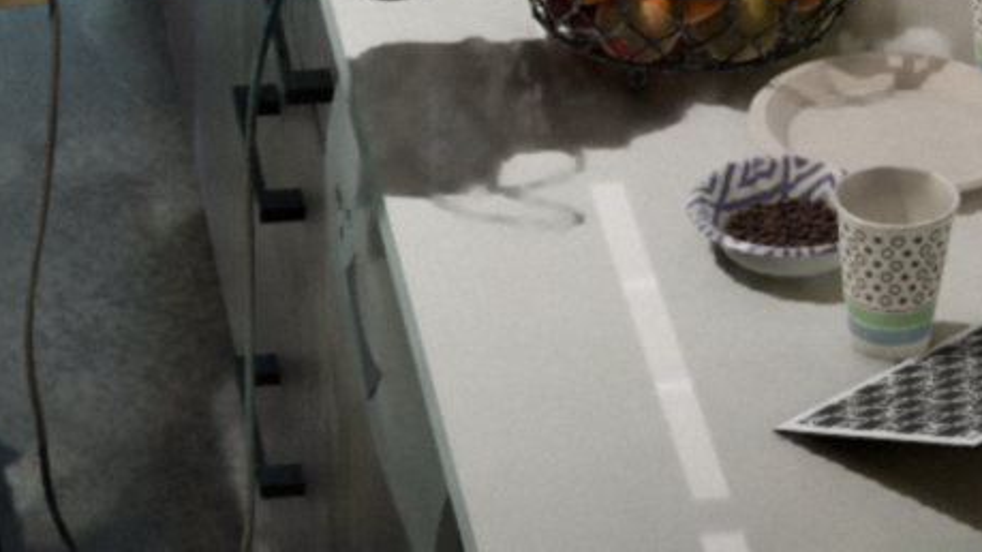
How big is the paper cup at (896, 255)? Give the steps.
Physical span ≈ 14.1 cm
Opposite edges: (896, 165), (896, 361)
Span in the image = 361 − 165 = 196 px
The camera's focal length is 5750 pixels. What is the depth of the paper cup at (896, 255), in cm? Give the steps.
Distance from the camera = focal length × physical span ÷ span in the image = 5750 × 14.1 ÷ 196 = 413.6 cm
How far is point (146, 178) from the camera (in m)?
6.10
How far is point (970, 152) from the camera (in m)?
4.39
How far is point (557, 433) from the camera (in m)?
4.05
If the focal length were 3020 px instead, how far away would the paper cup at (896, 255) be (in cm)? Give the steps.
Distance from the camera = focal length × physical span ÷ span in the image = 3020 × 14.1 ÷ 196 = 217.3 cm
